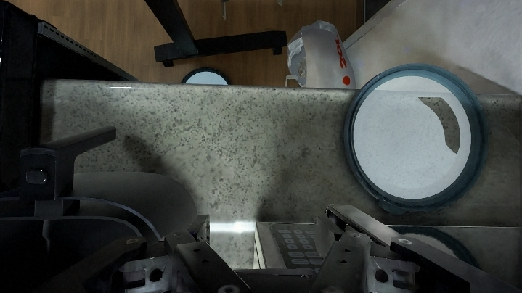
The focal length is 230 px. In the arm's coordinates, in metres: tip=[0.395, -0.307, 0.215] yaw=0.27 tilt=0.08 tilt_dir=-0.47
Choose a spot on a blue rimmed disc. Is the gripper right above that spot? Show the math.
Blue rimmed disc: at (433, 178)
Where the gripper would land: (245, 172)
Gap right in the picture ≈ 0.339 m
Gap up in the picture ≈ -0.013 m
Picture right, in the arm's axes = (cos(yaw), sin(yaw)) = (cos(0.27), sin(0.27)) = (0.964, 0.267)
Picture up, in the arm's axes = (-sin(yaw), cos(yaw)) = (-0.267, 0.964)
Move = gap right × picture right + gap up × picture up = 0.339 × (0.964, 0.267) + (-0.013) × (-0.267, 0.964) = (0.330, 0.078) m
Target = tip + move = (0.395, -0.307) + (0.330, 0.078) = (0.725, -0.229) m
Length of the move = √(0.330² + 0.078²) = 0.339 m
Lined up (within 0.02 m)? 0.339 ≥ 0.02, so no
